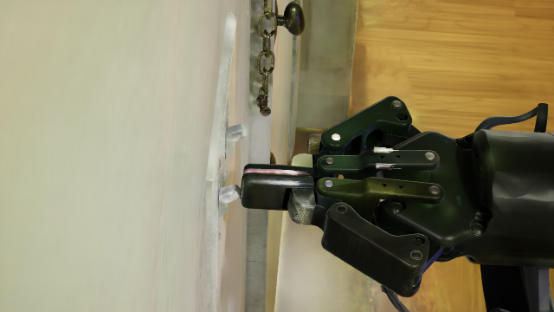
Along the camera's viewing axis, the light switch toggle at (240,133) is 86.8 centimetres out.
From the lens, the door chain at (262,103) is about 114.0 centimetres away.
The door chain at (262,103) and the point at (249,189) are 31.9 centimetres apart.
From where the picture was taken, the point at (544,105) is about 87.5 centimetres away.
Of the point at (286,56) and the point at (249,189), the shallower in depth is the point at (249,189).
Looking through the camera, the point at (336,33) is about 257.2 centimetres away.
